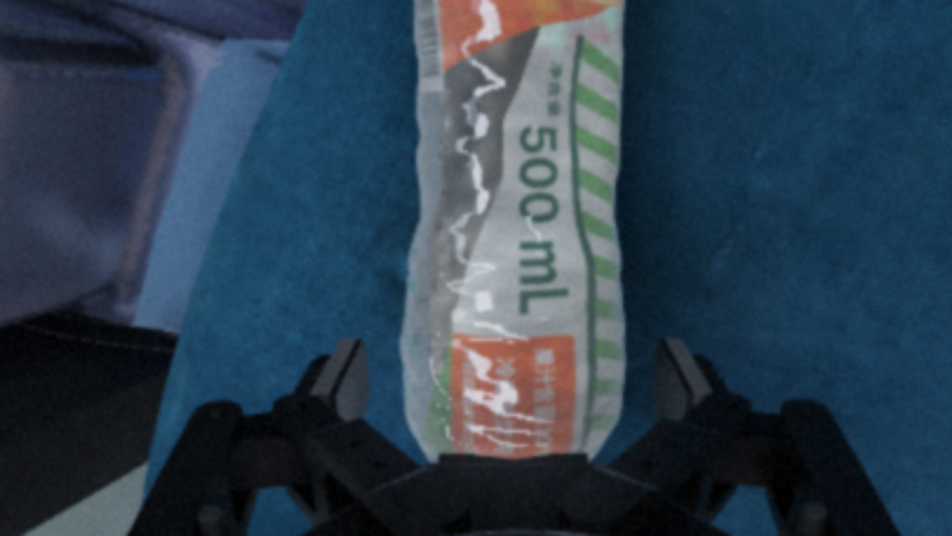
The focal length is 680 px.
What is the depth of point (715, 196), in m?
0.211
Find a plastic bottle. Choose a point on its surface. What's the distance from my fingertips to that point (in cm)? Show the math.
Where the fingertips would meet: pixel (510, 361), depth: about 20.0 cm
Plastic bottle: pixel (539, 339), depth: about 16.6 cm
Forward = object depth - fingertip depth = 16.6 - 20.0 = -3.4 cm
Right of the fingertips: about 0.7 cm
Down from the fingertips: about -1.5 cm
Distance = sqrt(forward^2 + right^2 + down^2) = sqrt((-3.4)^2 + 0.7^2 + (-1.5)^2) = 3.8 cm
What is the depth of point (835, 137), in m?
0.198
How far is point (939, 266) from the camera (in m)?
0.192
